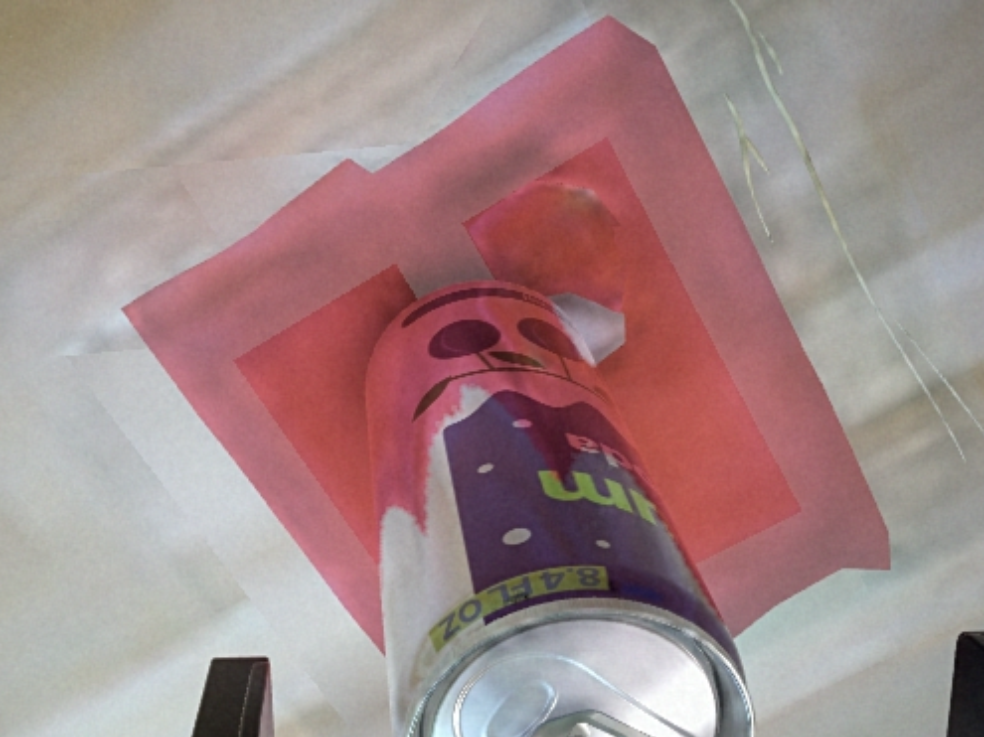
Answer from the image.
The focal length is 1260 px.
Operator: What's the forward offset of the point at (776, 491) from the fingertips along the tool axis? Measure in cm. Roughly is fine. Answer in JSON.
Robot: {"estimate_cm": 15}
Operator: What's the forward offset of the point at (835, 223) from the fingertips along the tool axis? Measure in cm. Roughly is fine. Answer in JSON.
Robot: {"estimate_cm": 13}
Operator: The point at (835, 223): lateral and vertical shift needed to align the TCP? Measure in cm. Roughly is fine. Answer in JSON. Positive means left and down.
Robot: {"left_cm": -8, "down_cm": -5}
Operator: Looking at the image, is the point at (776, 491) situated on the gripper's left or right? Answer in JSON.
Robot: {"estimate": "right"}
